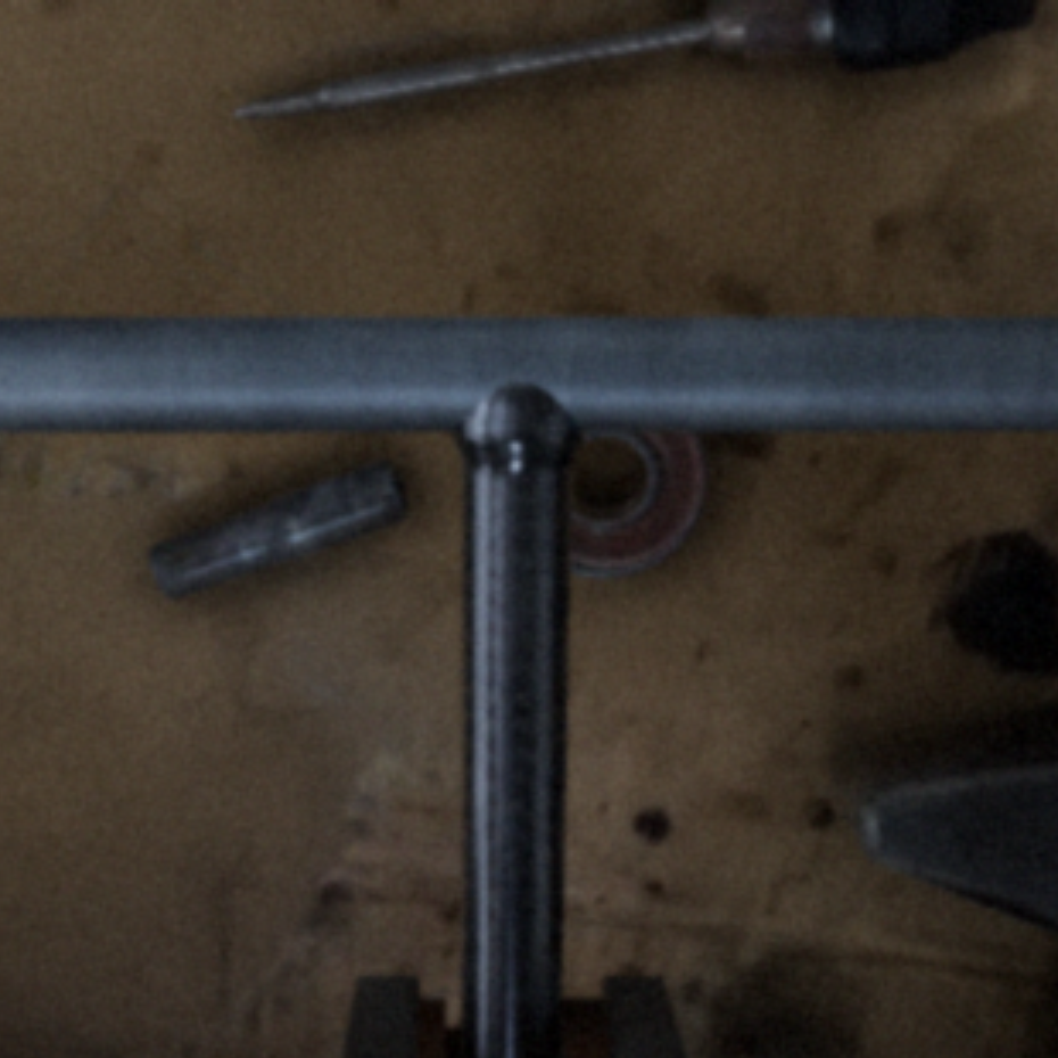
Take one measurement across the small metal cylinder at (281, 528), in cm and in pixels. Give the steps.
Actual size ~ 5.3 cm
Endpoints: (153, 574), (402, 486)
Size in pixels = sqrt((402 - 153)**2 + (574 - 486)**2) = 264 px
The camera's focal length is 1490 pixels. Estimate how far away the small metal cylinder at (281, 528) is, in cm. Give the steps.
Distance from the camera = focal length * actual size / size in pixels = 1490 * 5.3 / 264 = 29.9 cm
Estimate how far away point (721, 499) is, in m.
0.300
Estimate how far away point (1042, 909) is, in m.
0.283
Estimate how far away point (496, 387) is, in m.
0.090
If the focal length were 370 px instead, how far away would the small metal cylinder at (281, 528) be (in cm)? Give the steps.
Distance from the camera = focal length * actual size / size in pixels = 370 * 5.3 / 264 = 7.4 cm
